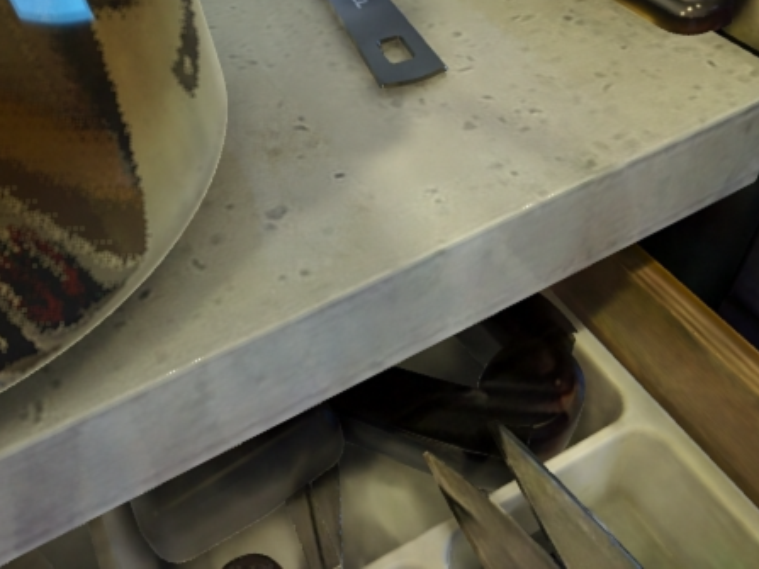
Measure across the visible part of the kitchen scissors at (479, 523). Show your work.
Actual size ≈ 1.5 cm
Opposite edges: (467, 536), (499, 504)
Size in the image = √((499 − 467)² + (536 − 504)²) = 45 px
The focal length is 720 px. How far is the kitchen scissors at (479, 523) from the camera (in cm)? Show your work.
Distance = focal length × actual size ÷ size in the image = 720 × 1.5 ÷ 45 = 24.0 cm
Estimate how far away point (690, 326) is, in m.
0.227
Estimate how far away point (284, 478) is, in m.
0.272
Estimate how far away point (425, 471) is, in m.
0.283
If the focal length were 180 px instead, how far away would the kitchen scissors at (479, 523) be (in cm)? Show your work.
Distance = focal length × actual size ÷ size in the image = 180 × 1.5 ÷ 45 = 6.0 cm
